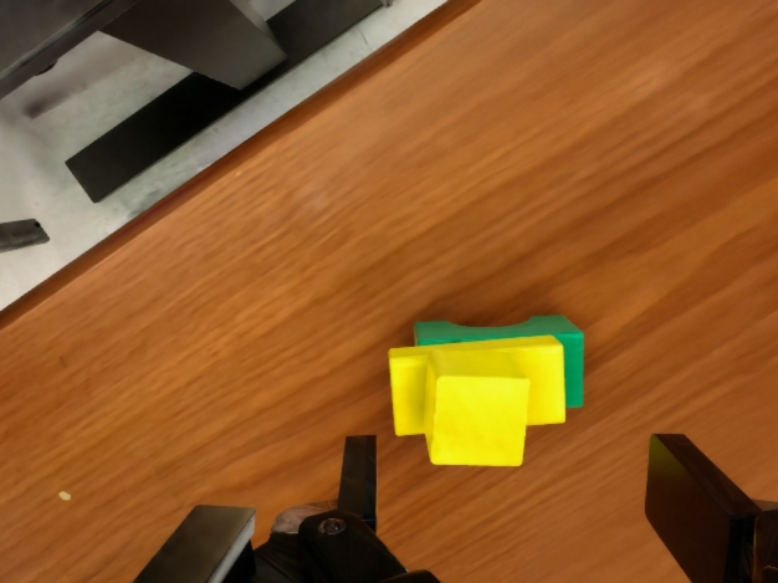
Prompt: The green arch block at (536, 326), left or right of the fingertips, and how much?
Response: 29 mm to the right

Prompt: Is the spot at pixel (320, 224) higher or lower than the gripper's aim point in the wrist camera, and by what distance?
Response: 42 mm up

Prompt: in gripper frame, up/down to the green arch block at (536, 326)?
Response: 5 mm up

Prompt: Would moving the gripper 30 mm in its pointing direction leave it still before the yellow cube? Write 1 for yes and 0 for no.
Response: 1

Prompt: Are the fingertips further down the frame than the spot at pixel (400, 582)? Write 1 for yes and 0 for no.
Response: 0

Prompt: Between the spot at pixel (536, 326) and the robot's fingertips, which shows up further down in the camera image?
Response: the robot's fingertips

